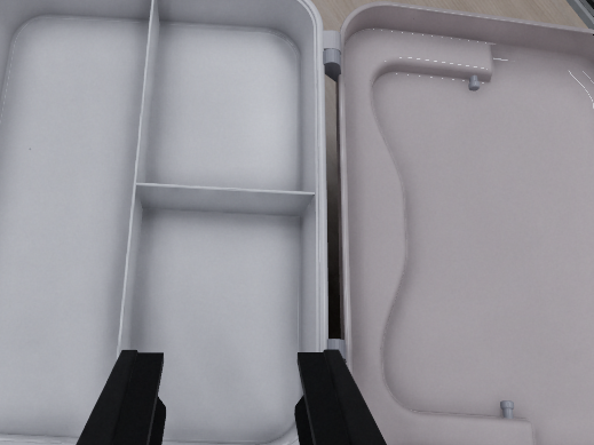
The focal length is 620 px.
**Looking at this frame, how far are the fingertips from the spot at <537, 281>?**
18cm.

**Which way should the end effector shift to line up with the spot at <97, 172>, left or right?**
Going by the photo, left.

**In gripper-forward terms, how far away is the spot at <456, 325> from the tips?**
9cm or so.

**Find the gripper-frame vertical offset from the pointing axis to the spot at <97, 172>.**
3cm up in the wrist view.

**How far forward must the end effector still travel before its fingertips draw even with the spot at <97, 172>?**
Looks like 13cm.

**Looking at the image, how far left or right of the fingertips is the spot at <456, 325>?**
It's 10cm to the right.

